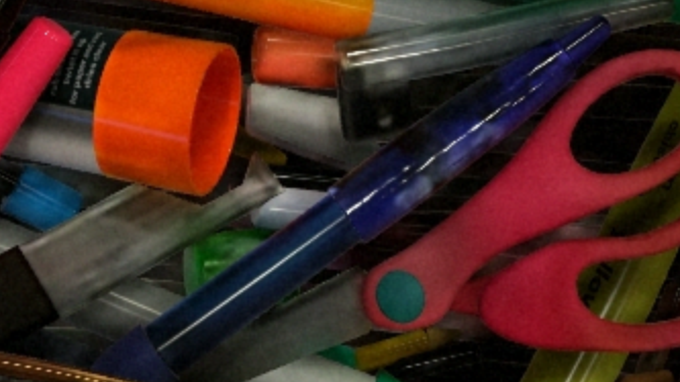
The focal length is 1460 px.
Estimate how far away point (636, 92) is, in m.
0.311
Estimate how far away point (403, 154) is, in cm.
25.3
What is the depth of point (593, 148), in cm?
30.8
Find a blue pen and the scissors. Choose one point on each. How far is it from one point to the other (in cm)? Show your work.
Blue pen: pixel (429, 166), depth ≈ 25.2 cm
Scissors: pixel (499, 219), depth ≈ 25.8 cm
Difference in the image plane ≈ 1.6 cm
Depth difference = 25.8 - 25.2 = 0.6 cm
Total distance = √(difference in the image plane² + depth difference²) = √(1.6² + 0.6²) = 1.7 cm
